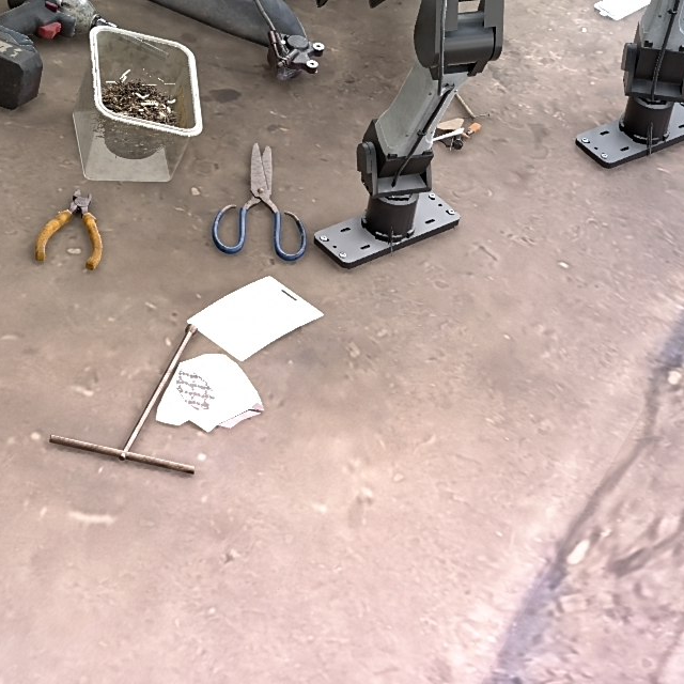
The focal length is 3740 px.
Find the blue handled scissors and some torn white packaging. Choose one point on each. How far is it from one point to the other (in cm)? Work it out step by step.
Blue handled scissors: pixel (263, 171), depth: about 485.0 cm
Torn white packaging: pixel (211, 381), depth: about 451.4 cm
Gap across the image: about 27.4 cm
Depth gap = 485.0 - 451.4 = 33.6 cm
Total distance = sqrt(gap across the image^2 + depth gap^2) = sqrt(27.4^2 + 33.6^2) = 43.4 cm
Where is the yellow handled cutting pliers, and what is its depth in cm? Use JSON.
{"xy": [81, 202], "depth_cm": 472.8}
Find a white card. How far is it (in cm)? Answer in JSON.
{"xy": [268, 307], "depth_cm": 463.5}
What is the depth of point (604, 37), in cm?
522.6
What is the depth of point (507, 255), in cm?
480.3
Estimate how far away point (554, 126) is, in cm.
504.1
